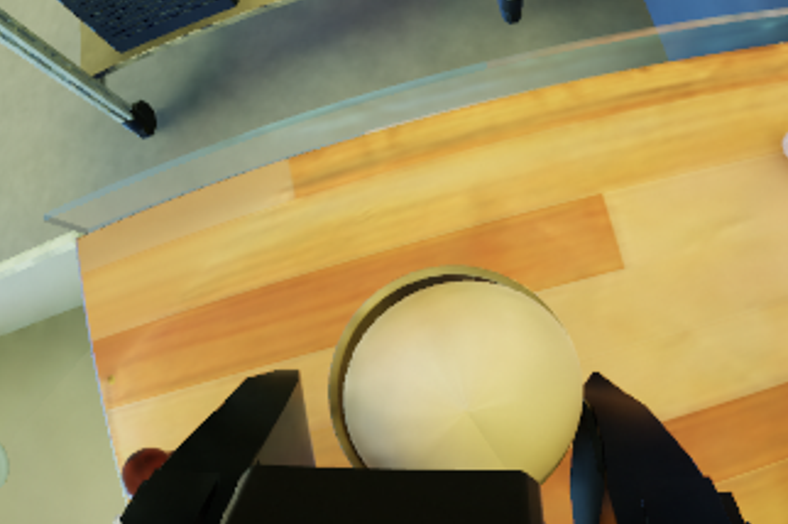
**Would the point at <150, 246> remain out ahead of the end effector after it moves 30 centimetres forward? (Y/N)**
N

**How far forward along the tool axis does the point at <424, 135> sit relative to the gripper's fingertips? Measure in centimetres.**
14.9 centimetres

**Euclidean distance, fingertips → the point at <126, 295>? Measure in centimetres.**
18.8 centimetres

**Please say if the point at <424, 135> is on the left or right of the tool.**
left

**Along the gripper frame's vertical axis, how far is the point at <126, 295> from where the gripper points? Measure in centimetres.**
2.5 centimetres down

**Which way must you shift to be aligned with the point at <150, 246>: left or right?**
left

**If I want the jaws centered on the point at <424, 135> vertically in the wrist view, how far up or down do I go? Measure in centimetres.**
3.0 centimetres up

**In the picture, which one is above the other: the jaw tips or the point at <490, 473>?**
the jaw tips

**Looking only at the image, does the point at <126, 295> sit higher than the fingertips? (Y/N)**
Y

